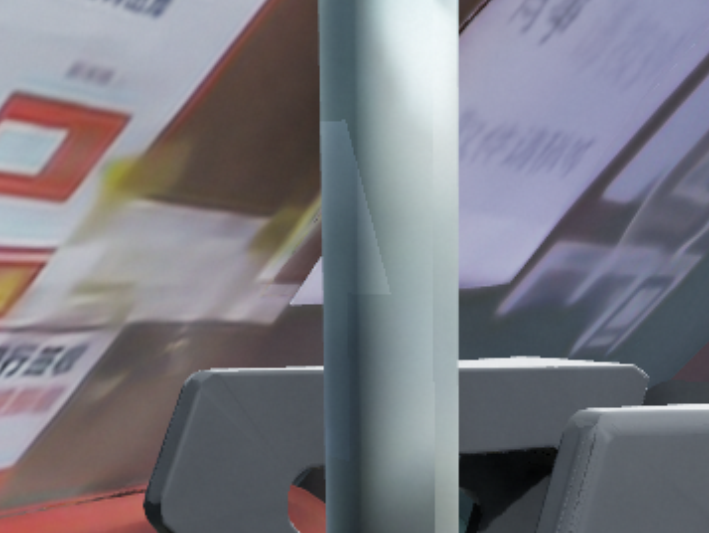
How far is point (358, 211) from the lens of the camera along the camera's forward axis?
9.5 centimetres

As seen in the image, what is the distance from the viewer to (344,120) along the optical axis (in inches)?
3.76

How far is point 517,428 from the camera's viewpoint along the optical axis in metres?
0.176

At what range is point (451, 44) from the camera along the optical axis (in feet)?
0.317

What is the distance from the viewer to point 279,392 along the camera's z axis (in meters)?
0.148

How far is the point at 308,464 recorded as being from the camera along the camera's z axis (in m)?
0.150

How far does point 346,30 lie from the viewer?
0.312 feet

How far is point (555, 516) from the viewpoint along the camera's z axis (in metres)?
0.108
